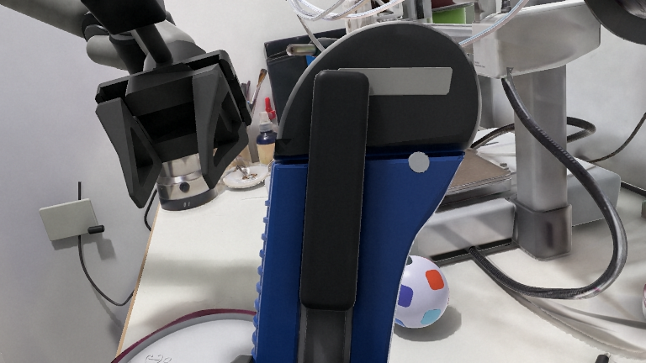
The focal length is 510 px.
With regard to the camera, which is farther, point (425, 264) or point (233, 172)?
point (233, 172)

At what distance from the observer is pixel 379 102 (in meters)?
0.103

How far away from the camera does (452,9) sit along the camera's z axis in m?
0.917

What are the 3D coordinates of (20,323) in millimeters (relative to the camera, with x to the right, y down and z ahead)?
(-663, 311, 1127)

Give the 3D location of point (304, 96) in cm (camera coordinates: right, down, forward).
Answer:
(-0.4, -1.7, 10.4)

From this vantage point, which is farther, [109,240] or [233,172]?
[109,240]

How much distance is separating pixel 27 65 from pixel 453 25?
0.820 metres

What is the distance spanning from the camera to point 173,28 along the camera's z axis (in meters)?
0.423

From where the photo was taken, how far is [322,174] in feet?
0.331

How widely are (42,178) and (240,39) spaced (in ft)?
1.625

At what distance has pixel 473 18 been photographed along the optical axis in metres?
1.047

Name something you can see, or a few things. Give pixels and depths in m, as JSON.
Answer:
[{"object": "thick black cable", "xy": [572, 164], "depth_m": 0.401}, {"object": "blue utility knife", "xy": [352, 183], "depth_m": 0.101}]

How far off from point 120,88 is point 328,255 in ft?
1.080

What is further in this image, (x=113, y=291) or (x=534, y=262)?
(x=113, y=291)

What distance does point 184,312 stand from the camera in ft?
1.924

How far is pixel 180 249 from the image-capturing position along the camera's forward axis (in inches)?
29.59

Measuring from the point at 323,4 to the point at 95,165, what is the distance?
0.578 metres

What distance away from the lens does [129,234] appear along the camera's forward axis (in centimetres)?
111.9
